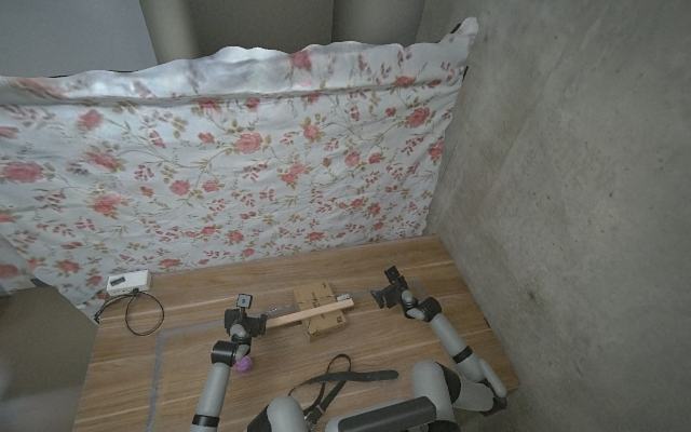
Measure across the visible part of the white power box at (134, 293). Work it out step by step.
Real size ≈ 21.4 cm
Edges: (126, 324), (142, 270)
Size in the image = √((142 − 126)² + (324 − 270)²) = 56 px
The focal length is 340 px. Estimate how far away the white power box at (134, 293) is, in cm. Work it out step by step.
Distance from the camera = focal length × real size ÷ size in the image = 340 × 21.4 ÷ 56 = 129.9 cm
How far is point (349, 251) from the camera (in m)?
1.609
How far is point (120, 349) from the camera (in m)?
1.210
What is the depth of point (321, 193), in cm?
136.3
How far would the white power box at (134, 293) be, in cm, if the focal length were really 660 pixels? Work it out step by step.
Distance from the camera = focal length × real size ÷ size in the image = 660 × 21.4 ÷ 56 = 252.2 cm
